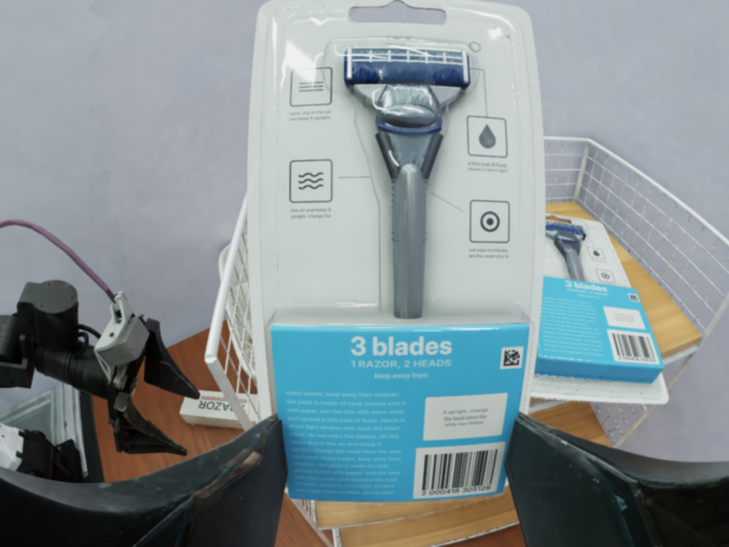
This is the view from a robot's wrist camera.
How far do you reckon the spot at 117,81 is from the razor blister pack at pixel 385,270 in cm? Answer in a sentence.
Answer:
In the real scene, the spot at 117,81 and the razor blister pack at pixel 385,270 are separated by 62.8 cm, point to point.
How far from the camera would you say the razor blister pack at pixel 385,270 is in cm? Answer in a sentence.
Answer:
The camera sees the razor blister pack at pixel 385,270 at a depth of 11.0 cm.
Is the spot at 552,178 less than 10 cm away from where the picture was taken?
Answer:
no
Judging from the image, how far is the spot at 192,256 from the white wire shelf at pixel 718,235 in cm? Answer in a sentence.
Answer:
The distance from the spot at 192,256 to the white wire shelf at pixel 718,235 is 81.7 cm.
